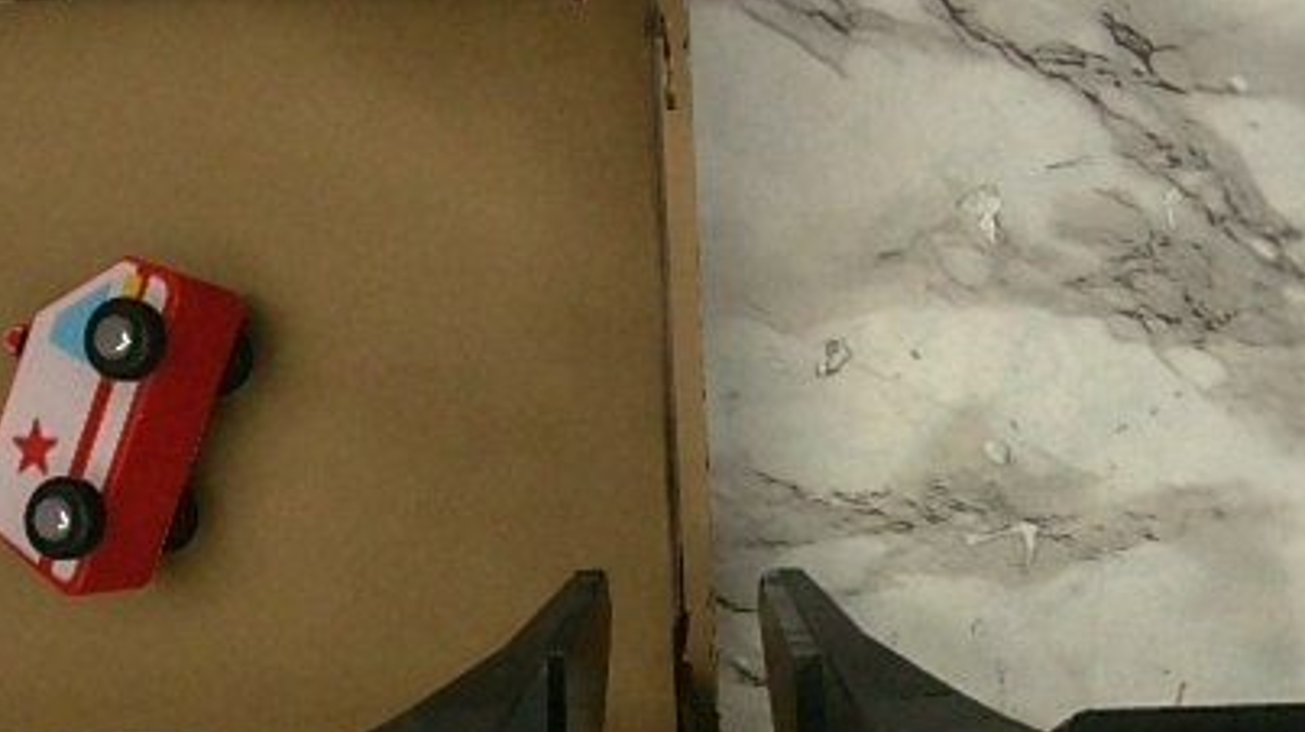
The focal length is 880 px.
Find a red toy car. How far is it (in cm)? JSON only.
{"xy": [144, 364], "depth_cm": 16.7}
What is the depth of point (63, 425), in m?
0.176
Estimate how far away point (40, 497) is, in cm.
17.0
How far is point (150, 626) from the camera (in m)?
0.201
